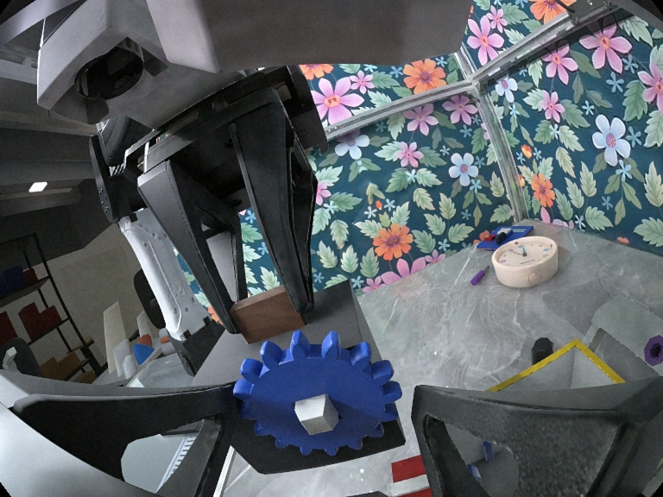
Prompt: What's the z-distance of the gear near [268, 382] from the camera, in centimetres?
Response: 7.2 centimetres

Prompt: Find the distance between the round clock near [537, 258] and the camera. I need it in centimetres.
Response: 38.0 centimetres

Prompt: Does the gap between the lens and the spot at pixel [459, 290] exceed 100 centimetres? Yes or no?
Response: no

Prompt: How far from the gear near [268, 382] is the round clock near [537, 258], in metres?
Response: 0.477 metres

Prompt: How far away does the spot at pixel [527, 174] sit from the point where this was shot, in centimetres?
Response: 57.7 centimetres

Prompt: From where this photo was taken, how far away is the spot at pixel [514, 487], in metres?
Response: 0.111 metres

